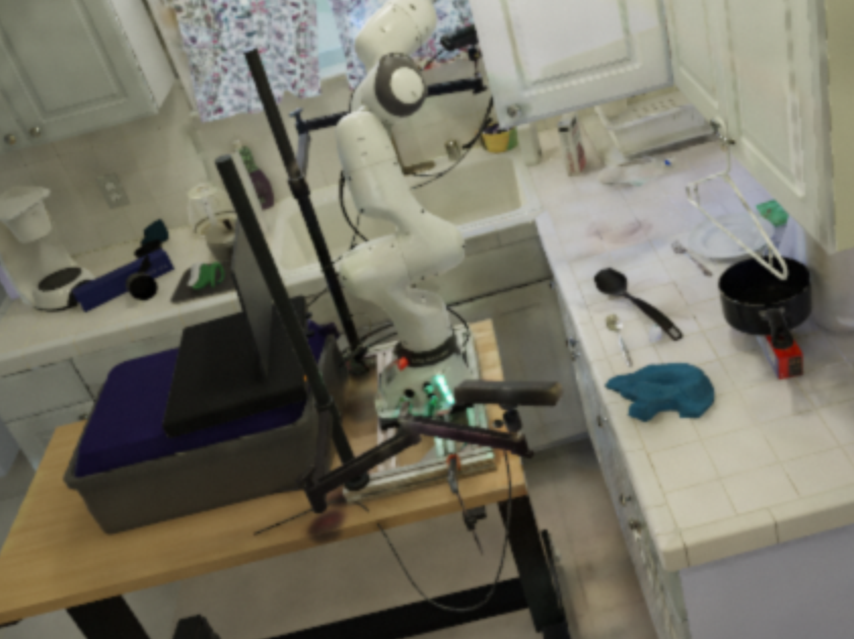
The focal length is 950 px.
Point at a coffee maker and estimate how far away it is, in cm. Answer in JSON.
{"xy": [37, 266], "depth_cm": 295.7}
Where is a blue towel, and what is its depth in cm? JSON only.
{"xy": [680, 380], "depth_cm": 188.9}
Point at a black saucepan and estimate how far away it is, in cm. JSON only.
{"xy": [763, 299], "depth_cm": 202.8}
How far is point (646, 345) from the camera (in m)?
2.078
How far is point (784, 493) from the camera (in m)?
1.633
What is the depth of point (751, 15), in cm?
137.9
